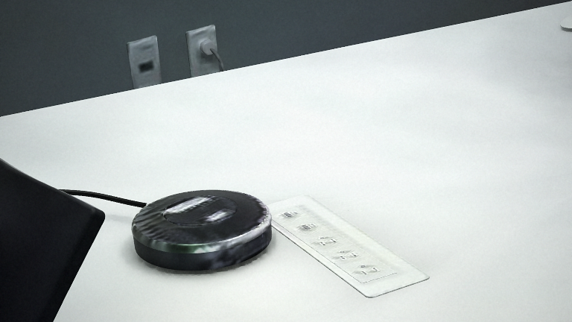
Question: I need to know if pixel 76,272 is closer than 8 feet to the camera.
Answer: yes

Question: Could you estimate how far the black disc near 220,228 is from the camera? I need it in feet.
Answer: 4.3 feet

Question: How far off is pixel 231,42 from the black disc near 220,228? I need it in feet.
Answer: 5.6 feet

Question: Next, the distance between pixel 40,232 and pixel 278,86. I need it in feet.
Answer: 2.7 feet

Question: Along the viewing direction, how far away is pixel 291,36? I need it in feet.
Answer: 10.0 feet

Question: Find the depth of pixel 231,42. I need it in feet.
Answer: 9.8 feet

